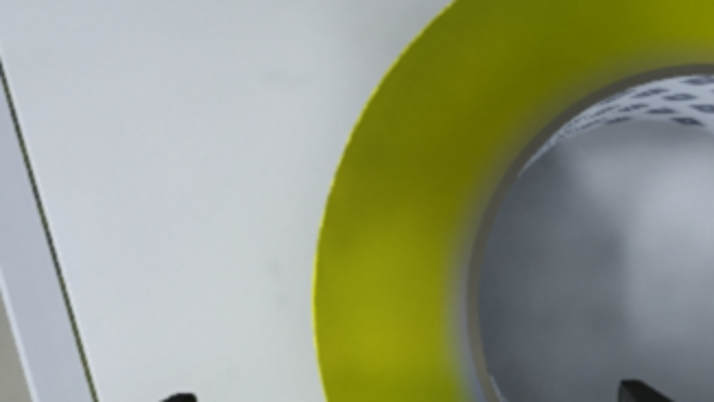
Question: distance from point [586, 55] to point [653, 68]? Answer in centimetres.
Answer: 1.2

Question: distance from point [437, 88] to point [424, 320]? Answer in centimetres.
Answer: 3.9

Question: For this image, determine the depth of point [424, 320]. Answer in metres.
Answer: 0.151

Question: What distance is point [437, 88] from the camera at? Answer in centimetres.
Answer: 15.4

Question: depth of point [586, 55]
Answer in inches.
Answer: 6.0

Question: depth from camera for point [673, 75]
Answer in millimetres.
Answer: 150

